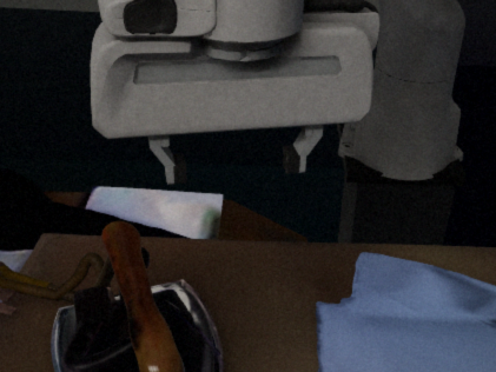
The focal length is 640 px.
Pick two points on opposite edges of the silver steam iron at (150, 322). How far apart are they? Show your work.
Actual size ≈ 15.6 cm
Edge pixels: (54, 322), (214, 322)
Size in the image = 214 - 54 = 160 px
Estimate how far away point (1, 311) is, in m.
0.643
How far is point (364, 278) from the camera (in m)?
0.730
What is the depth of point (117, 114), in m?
0.426
